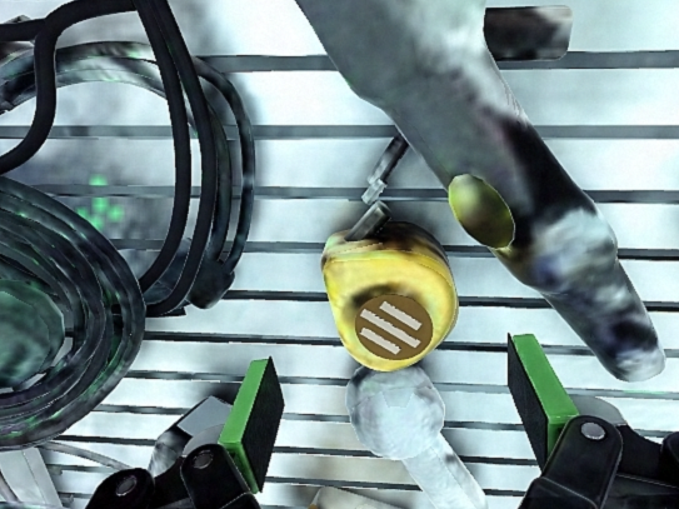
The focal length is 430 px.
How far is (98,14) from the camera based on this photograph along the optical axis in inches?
6.73

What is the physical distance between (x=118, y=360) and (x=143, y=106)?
5.08 inches

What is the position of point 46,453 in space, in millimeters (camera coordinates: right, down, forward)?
(-211, 144, 315)

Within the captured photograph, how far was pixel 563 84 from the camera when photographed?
185 mm

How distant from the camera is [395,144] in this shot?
0.194m

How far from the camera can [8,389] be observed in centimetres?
28.1

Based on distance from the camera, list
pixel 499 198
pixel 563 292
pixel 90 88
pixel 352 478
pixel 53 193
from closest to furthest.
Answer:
pixel 499 198
pixel 563 292
pixel 90 88
pixel 53 193
pixel 352 478

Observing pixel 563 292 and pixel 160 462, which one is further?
pixel 160 462

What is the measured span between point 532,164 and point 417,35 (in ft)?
0.208

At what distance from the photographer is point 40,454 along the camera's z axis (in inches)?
12.45

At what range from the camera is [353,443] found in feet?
0.932

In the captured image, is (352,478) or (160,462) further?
(352,478)

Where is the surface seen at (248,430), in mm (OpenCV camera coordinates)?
(-26, 50, 121)

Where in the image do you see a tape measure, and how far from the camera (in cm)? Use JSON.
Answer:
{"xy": [402, 298], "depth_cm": 18.5}

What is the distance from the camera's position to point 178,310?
0.250 m

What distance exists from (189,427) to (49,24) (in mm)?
202

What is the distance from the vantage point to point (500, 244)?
166mm

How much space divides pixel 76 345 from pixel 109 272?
0.052 metres
